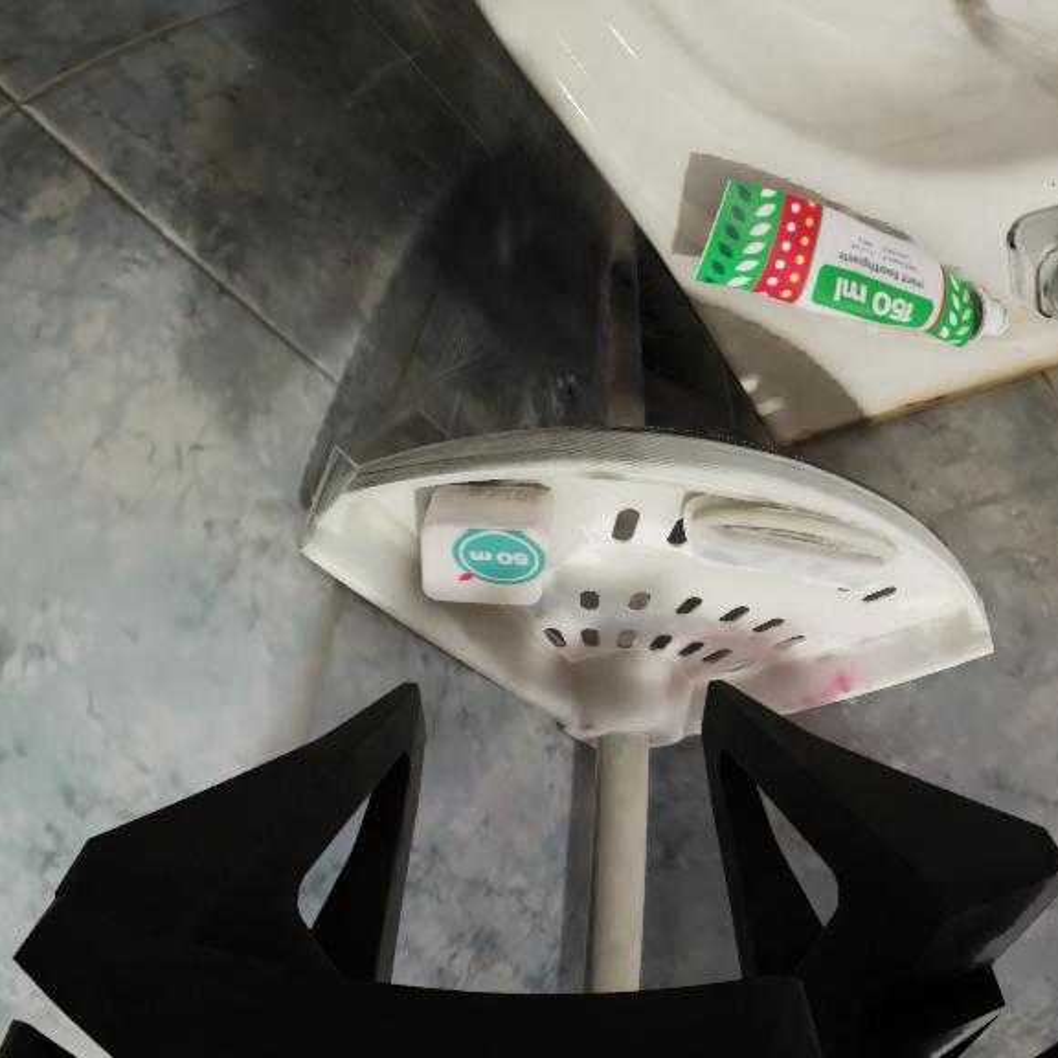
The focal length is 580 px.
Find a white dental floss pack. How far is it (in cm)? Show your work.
Pixel: (465, 546)
Edges: (420, 542), (548, 546)
Span in pixels = √((548 - 420)² + (546 - 542)²) = 128 px
Physical span ≈ 3.9 cm
Depth = focal length × physical span / span in pixels = 580 × 3.9 / 128 = 17.7 cm
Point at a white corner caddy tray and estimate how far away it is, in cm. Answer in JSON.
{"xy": [935, 636], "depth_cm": 22.0}
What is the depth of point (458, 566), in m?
0.182
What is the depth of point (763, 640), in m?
0.243
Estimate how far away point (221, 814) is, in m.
0.053
